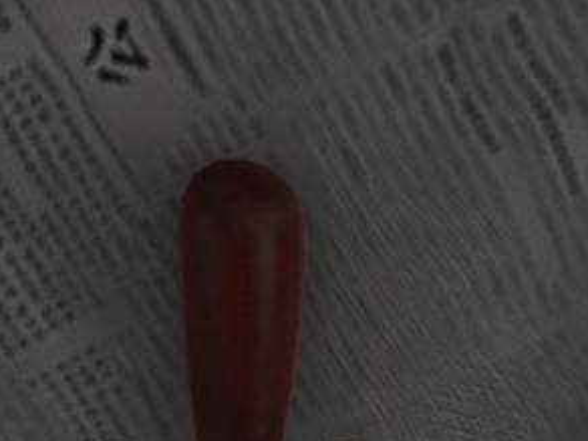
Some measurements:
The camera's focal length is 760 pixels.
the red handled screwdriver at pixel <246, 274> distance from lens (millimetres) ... 136
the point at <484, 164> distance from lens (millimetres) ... 156
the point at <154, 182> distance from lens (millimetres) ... 155
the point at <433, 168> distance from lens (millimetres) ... 157
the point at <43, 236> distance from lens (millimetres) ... 159
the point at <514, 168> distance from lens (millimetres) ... 156
